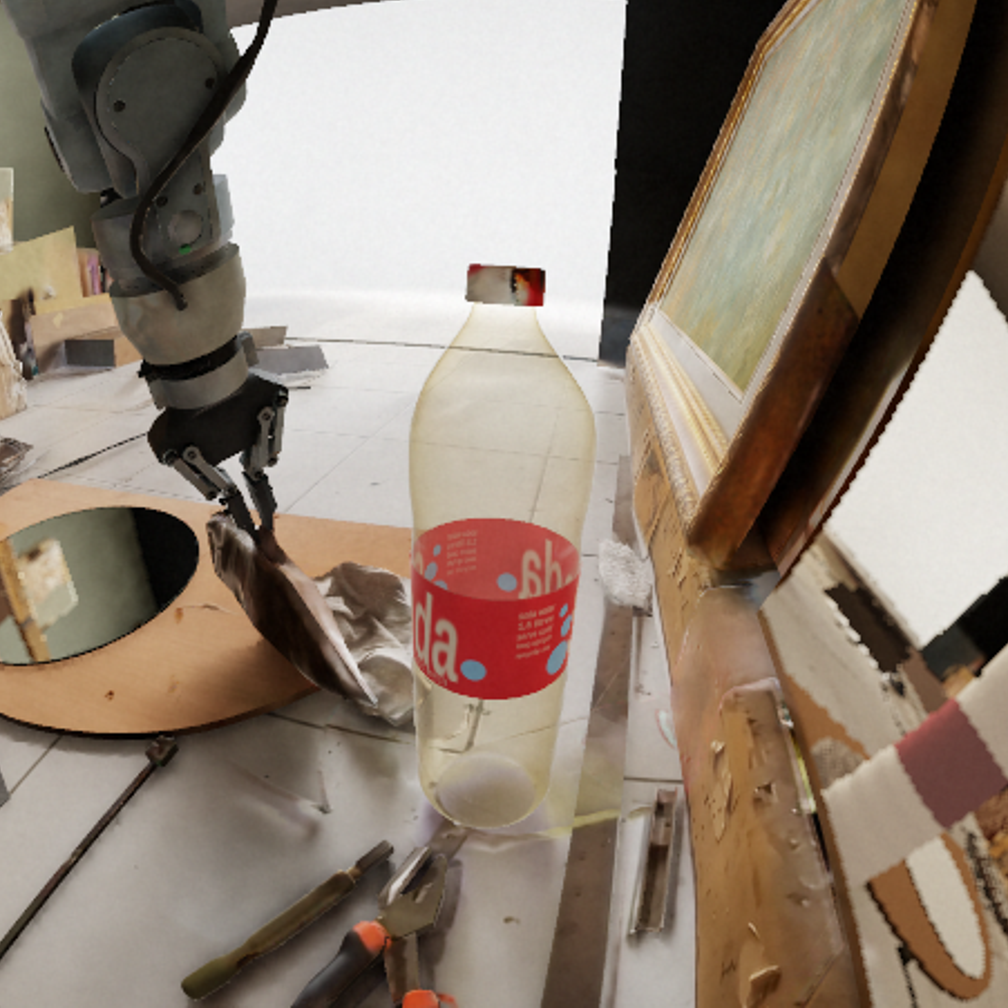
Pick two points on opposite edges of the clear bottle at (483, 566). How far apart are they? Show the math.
Real span ≈ 7.7 cm
Edges: (411, 566), (581, 566)
Apparent span = 581 - 411 = 170 px
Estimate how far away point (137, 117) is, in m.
0.153
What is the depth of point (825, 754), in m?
0.232
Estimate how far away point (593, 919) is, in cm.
24.9
